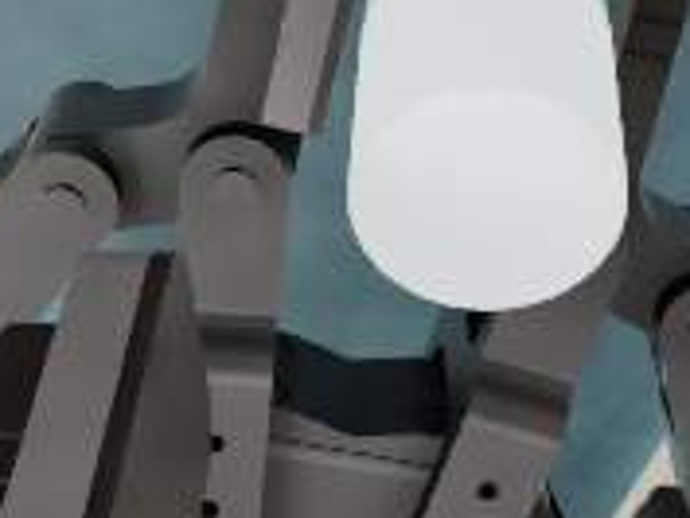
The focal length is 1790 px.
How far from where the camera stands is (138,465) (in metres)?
0.116

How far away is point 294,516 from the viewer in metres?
0.219

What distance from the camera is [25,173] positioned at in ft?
0.654

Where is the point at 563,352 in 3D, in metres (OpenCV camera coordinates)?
(0.026, 0.011, 0.209)

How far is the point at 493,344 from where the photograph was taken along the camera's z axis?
20.8cm

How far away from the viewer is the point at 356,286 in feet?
1.511

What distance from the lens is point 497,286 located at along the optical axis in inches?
6.08

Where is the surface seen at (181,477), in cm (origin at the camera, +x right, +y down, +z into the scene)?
(-1.2, 1.6, 13.0)

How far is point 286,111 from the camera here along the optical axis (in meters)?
0.197

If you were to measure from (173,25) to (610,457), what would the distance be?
0.178 metres

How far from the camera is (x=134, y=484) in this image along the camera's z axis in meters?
0.115

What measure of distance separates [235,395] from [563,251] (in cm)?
6.4

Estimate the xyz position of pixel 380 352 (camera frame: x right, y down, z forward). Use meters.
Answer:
(0.009, 0.025, 0.475)

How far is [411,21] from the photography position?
15.4 cm
